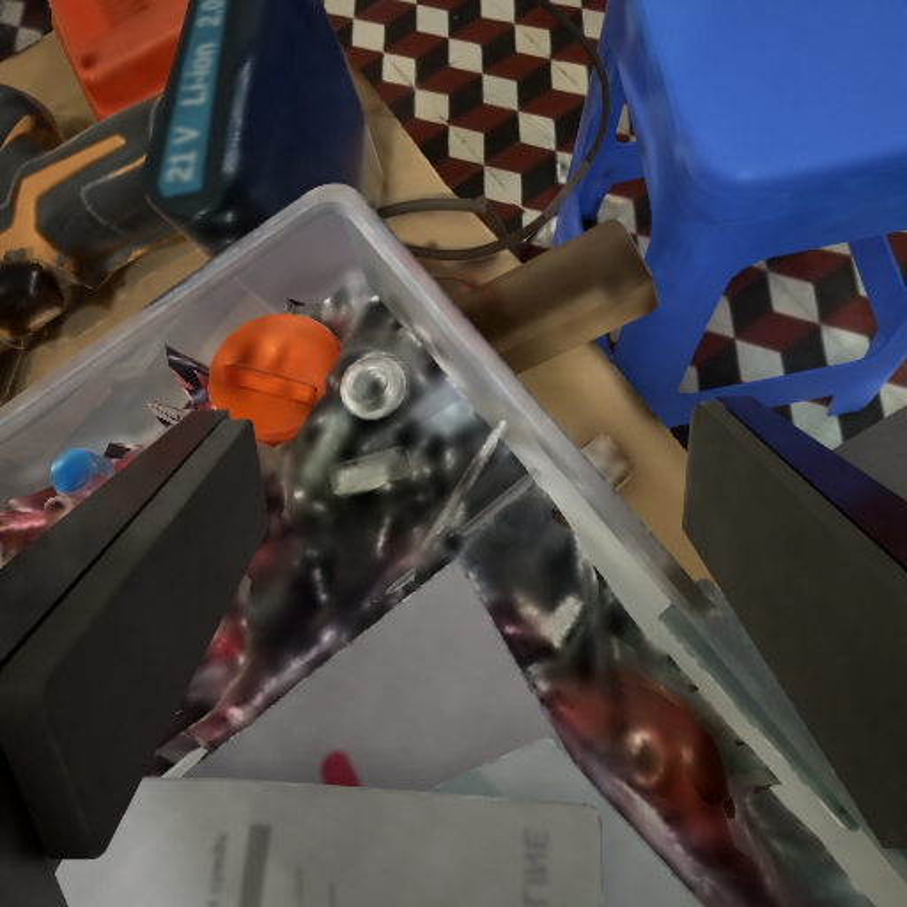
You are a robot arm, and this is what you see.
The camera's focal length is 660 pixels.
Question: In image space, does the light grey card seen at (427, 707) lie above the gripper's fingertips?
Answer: No.

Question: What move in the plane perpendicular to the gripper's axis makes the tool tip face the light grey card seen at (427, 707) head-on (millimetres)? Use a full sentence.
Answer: Relative to where the gripper currently aims, the light grey card seen at (427, 707) lies 6 mm left and 47 mm down.

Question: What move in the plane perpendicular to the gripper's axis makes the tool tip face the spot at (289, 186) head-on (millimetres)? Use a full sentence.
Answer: Relative to where the gripper currently aims, the spot at (289, 186) lies 50 mm left and 26 mm up.

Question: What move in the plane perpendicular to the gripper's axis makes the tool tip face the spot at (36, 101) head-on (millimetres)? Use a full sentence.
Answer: Relative to where the gripper currently aims, the spot at (36, 101) lies 183 mm left and 57 mm up.

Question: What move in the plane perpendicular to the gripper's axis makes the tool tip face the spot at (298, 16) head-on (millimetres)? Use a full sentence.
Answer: Relative to where the gripper currently aims, the spot at (298, 16) lies 48 mm left and 72 mm up.

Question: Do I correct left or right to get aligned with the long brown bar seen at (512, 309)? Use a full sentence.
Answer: To center on the long brown bar seen at (512, 309), the arm must translate right.

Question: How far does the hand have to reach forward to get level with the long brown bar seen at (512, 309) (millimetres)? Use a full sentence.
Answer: Projected onto the approach axis, the distance from the fingertips to the long brown bar seen at (512, 309) comes to 119 mm.

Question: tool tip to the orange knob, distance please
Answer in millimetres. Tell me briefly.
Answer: The orange knob sits 70 mm from the gripper's fingertips.

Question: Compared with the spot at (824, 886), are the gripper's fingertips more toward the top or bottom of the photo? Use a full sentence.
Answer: The gripper's fingertips are nearer the top of the photo than the spot at (824, 886).

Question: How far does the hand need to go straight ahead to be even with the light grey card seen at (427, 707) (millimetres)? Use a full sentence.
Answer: In the pointing direction, the distance still to close between the jaws and the light grey card seen at (427, 707) is 10 mm.

